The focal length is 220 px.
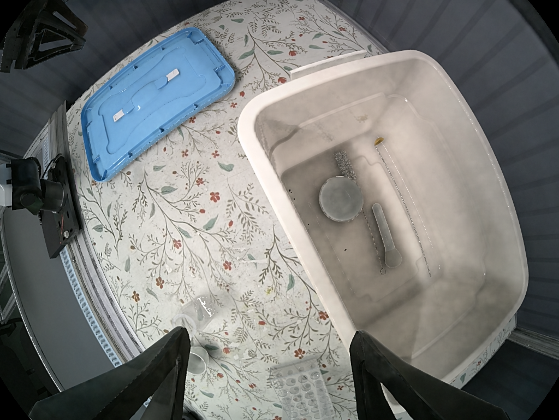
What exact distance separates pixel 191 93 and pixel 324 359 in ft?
1.67

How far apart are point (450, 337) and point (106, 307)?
21.86 inches

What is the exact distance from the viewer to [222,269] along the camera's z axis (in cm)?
32.1

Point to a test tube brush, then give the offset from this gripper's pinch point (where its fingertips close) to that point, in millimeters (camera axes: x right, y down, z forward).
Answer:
(348,174), offset (106, -114, 232)

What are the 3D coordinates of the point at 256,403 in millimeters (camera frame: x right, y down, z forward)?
(-40, 344, 293)

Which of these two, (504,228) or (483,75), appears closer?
(504,228)

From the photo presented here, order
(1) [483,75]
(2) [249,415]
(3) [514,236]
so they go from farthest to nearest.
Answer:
(2) [249,415] > (1) [483,75] > (3) [514,236]

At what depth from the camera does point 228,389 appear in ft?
0.97

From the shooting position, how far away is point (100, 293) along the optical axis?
31.8 cm

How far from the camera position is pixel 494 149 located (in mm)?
272

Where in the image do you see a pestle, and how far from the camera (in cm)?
(390, 259), 29.2 cm

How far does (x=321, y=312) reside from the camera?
0.31 meters

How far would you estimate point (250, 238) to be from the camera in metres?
0.33

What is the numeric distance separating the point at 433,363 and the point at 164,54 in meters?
0.68

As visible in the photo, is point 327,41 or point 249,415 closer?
point 249,415

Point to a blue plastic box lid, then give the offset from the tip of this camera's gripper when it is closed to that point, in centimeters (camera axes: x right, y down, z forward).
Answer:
[111,139], offset (-33.1, -20.1, 25.2)

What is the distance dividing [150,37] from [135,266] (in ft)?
1.92

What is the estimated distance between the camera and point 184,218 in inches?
12.99

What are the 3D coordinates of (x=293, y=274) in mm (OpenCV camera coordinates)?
(21, 95, 319)

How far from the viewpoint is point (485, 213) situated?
0.19 meters
